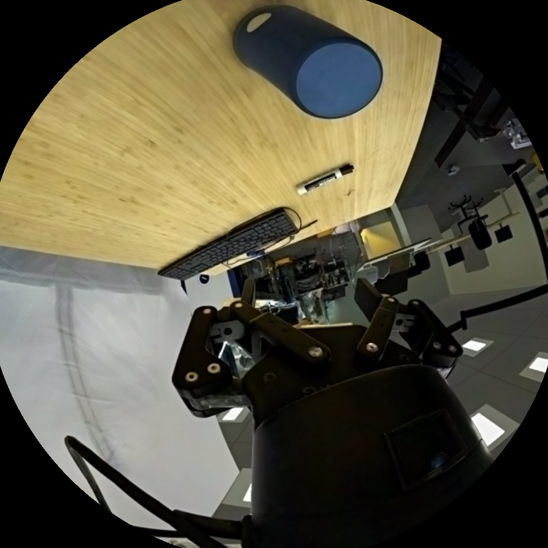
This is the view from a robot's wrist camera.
(1) How far is the dark blue cup located at (337, 62) from me, looking through this camera? Round it.
Solution: 6 centimetres
(2) Identify the one closer to the camera: point (368, 383) or the black marker located at (333, 174).
Solution: point (368, 383)
(3) How much distance separates the camera from point (145, 240)? Round it.
Solution: 38 centimetres
(4) What's the distance from my viewpoint to the black keyboard located at (195, 262)? Round it.
Solution: 56 centimetres
(5) How much extra distance from the camera does point (214, 171) have compared with point (119, 147)? Round it.
Solution: 11 centimetres
(6) Depth to point (373, 347), please. Round it.
Solution: 7 centimetres
(7) Distance, the dark blue cup located at (337, 62) to the black marker located at (333, 174)? Round it.
Solution: 30 centimetres
